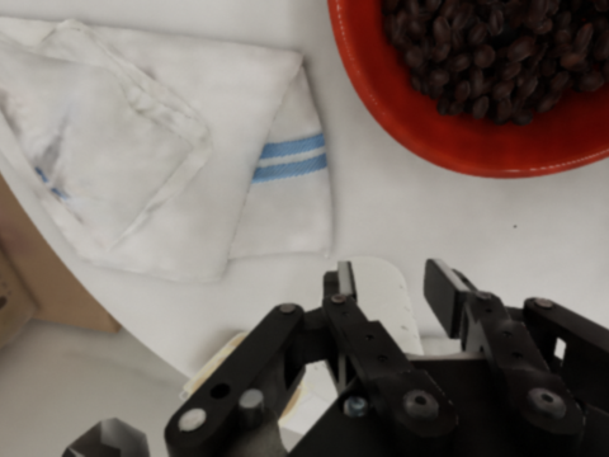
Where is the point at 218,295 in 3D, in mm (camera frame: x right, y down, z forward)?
(-77, 62, 314)

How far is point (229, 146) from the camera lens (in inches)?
8.54

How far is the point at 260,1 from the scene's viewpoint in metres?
0.171

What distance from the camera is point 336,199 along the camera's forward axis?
235mm

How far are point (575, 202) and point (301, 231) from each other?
188 mm

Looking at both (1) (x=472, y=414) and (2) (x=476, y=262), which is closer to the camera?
(1) (x=472, y=414)

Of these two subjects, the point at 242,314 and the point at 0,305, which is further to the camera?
the point at 0,305

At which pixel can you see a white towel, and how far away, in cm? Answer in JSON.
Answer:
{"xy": [144, 155], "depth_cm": 22.7}

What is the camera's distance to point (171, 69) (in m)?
0.193

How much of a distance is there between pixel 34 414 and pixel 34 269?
257 mm

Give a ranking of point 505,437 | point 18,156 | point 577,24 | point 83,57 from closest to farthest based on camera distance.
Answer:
point 505,437, point 577,24, point 83,57, point 18,156

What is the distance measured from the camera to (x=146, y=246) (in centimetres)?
28.2

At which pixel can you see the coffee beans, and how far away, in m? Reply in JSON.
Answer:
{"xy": [499, 28], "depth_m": 0.139}

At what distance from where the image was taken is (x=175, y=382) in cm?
70.7

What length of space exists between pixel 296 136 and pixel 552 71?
0.442 feet

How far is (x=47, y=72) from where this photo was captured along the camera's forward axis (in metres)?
0.204

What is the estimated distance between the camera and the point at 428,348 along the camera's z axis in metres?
0.295

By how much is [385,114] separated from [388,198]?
0.315 feet

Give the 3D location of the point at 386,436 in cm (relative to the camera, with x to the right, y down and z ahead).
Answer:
(1.7, 4.4, 6.9)
